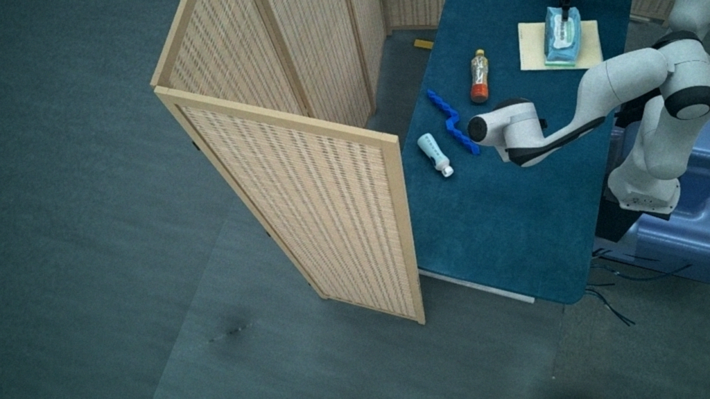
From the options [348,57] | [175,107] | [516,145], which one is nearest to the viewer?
[175,107]

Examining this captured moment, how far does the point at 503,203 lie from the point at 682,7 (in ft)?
2.624

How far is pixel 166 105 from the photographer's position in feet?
3.921

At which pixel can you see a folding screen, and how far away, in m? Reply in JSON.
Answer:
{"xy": [315, 170], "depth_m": 1.295}

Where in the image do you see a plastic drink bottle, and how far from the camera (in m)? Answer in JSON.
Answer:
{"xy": [478, 76], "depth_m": 2.130}

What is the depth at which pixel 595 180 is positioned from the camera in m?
1.974

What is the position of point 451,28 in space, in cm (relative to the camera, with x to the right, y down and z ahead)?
(38.2, -68.2, 229.8)

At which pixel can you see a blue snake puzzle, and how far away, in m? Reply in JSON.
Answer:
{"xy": [449, 111], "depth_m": 2.115}

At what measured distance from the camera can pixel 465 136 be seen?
6.834ft

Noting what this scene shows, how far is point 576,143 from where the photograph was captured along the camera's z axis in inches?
80.13

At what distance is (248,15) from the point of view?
1.558 meters

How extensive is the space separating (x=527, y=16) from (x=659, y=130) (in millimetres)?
899

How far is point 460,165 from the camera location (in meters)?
2.064

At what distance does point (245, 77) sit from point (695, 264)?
1.834 meters

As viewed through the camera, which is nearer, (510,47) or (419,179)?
(419,179)

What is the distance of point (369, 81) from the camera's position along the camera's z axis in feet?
9.286

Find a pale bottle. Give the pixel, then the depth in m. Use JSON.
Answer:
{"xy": [433, 152], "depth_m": 2.043}

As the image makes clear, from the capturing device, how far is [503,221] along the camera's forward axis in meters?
1.963

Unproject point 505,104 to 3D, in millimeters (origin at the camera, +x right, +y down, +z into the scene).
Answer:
(399, -251, 1536)

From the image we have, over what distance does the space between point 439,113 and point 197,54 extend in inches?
42.52

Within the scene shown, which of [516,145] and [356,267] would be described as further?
[356,267]
